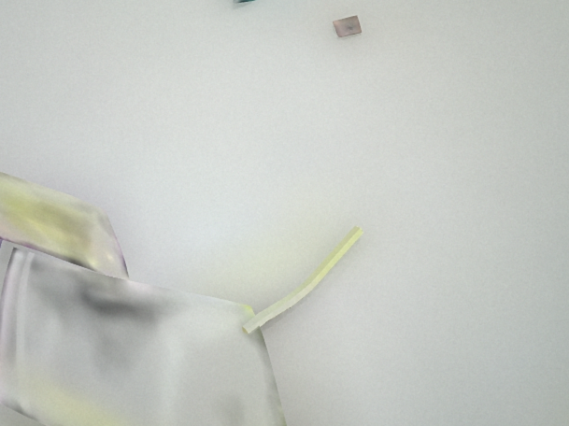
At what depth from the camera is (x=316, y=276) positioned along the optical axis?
31.4 cm

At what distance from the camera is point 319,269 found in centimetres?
31.5

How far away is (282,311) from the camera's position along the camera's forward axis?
30.9cm

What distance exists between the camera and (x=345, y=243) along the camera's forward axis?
1.051 ft

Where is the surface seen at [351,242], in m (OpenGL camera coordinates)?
(0.030, -0.013, -0.321)

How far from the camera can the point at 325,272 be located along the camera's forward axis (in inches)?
12.43

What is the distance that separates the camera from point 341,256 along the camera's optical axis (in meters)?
0.32

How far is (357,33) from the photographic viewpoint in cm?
41.2

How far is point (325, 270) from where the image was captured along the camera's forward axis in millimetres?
316

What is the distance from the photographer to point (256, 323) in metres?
0.30
